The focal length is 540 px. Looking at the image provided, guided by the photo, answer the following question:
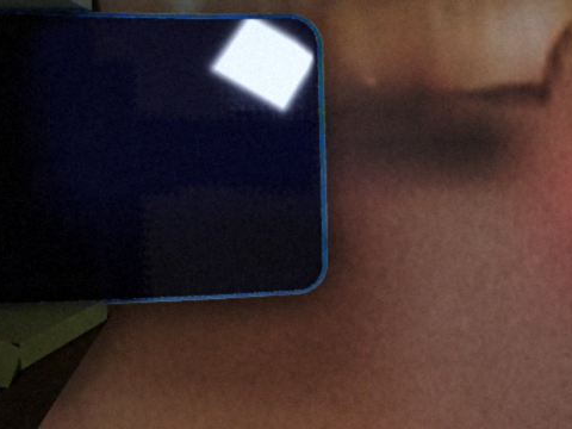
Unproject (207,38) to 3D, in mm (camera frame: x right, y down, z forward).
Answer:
(-21, -47, 146)

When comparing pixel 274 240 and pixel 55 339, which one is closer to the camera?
pixel 55 339

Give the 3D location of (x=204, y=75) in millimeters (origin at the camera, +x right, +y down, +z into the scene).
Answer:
(-22, -37, 147)

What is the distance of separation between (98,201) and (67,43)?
1.65 inches

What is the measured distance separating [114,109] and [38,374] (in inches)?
2.70

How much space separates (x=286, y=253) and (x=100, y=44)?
0.07m

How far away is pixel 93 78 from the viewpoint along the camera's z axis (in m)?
0.15

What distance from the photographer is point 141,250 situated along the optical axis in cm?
15.2

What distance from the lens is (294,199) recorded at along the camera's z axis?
15.3 centimetres

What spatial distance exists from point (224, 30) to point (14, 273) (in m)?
0.09

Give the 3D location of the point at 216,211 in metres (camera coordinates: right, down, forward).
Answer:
(-0.019, -0.001, 0.152)

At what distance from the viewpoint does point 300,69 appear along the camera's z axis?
0.15 metres

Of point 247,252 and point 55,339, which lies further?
point 247,252

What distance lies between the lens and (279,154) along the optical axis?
0.495 ft

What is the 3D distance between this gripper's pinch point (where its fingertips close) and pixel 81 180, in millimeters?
18

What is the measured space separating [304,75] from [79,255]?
0.08 meters

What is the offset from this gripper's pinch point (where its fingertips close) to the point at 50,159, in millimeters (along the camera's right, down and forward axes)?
(-1, 2, -16)

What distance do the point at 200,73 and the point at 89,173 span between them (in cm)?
4.0

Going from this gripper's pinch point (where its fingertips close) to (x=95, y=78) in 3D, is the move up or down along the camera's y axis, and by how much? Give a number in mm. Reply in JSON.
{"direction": "up", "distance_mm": 19}

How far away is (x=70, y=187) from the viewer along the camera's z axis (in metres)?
0.15

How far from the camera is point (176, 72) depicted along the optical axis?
14.7 cm

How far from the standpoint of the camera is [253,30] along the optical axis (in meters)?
0.15

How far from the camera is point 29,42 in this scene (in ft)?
0.47
